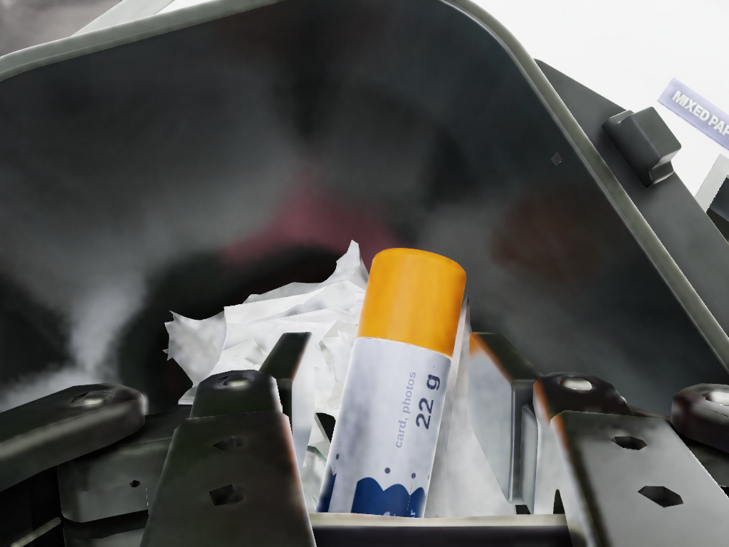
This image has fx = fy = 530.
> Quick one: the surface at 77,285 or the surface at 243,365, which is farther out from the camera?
surface at 243,365
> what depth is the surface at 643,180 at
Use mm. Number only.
109
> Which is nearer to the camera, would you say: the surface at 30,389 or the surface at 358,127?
surface at 30,389
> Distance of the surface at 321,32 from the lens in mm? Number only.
121
